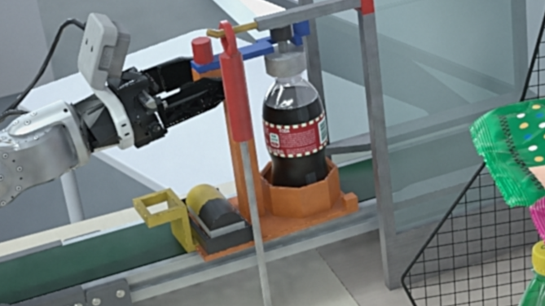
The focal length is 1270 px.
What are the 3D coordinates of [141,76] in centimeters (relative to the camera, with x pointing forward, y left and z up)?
(111.9, 11.5, 6.7)

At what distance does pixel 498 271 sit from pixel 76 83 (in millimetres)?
1133

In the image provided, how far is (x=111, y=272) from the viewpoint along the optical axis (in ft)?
3.882

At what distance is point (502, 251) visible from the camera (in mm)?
1261

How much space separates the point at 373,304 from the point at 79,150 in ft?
1.052

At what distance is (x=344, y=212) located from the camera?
121.9cm

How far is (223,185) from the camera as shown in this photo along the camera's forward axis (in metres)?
1.473

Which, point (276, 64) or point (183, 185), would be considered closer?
point (276, 64)

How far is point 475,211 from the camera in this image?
48.40 inches

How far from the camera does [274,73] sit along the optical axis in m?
1.171

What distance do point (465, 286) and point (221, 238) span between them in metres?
0.243

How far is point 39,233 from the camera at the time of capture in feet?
4.671

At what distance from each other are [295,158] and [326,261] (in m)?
0.148

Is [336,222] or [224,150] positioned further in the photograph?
[224,150]

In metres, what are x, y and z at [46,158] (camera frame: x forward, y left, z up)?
(1.090, 0.192, -0.004)

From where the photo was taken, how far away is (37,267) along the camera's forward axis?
1208 millimetres

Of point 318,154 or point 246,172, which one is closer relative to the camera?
point 246,172
